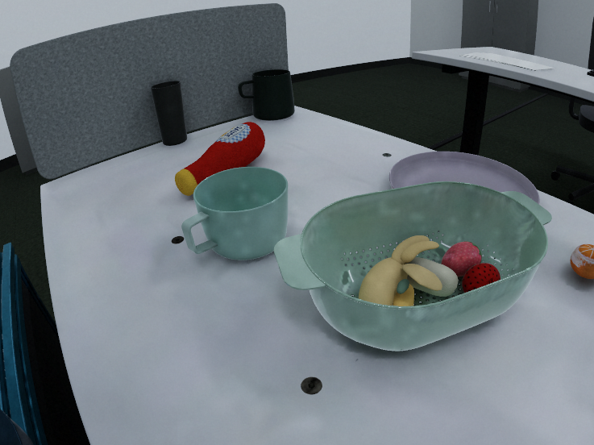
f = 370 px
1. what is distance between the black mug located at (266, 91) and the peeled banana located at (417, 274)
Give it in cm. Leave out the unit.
71.9
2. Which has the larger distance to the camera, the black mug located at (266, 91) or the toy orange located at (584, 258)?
black mug
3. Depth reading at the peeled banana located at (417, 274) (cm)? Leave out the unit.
35.5
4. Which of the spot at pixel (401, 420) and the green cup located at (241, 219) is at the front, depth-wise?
spot at pixel (401, 420)
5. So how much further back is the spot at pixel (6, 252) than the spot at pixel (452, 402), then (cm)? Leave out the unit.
21.9
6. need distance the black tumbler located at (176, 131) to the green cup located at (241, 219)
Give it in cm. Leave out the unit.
51.8
